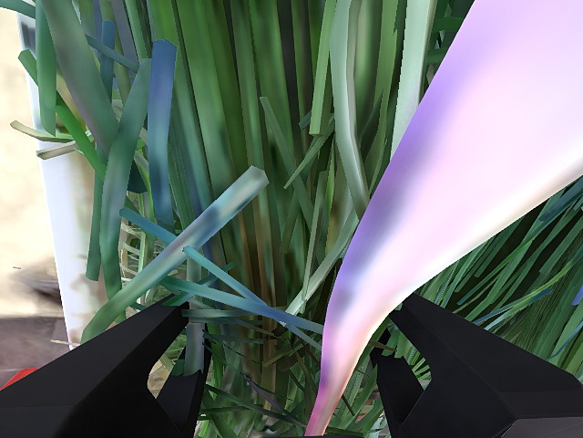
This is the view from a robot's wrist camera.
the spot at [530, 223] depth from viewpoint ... 0.16 m
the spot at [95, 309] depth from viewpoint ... 0.13 m
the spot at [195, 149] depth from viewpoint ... 0.06 m
